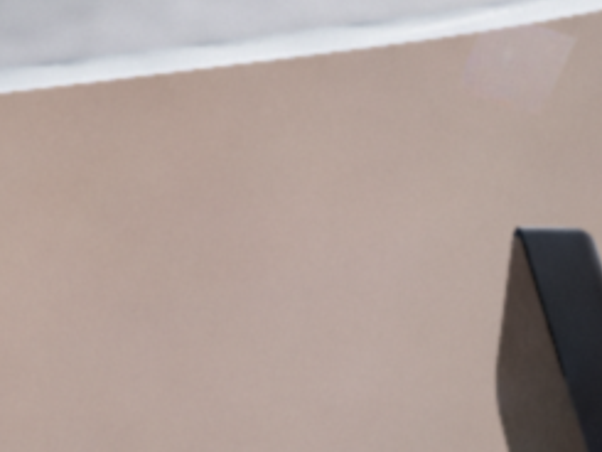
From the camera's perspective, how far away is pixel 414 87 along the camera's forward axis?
16.32 inches

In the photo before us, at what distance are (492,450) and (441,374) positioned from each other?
3.5cm

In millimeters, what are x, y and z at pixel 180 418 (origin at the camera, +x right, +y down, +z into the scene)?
(-38, 61, 483)

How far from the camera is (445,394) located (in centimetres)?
47.4

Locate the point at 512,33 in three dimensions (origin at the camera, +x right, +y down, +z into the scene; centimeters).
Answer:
(5.5, -5.1, 40.5)

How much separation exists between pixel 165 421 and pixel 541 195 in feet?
0.459

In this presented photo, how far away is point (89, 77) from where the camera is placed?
0.812 feet

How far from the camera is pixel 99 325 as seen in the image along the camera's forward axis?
464mm

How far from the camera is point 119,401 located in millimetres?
480

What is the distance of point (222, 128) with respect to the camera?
424 millimetres

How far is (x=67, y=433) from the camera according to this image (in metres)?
0.488

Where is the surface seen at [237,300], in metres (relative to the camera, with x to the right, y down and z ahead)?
(-0.019, 0.022, 0.457)

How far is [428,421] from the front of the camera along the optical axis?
480 mm

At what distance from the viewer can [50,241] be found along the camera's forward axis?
0.447 meters

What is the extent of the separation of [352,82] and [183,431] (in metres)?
0.136

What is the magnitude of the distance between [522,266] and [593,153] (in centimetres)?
28.1
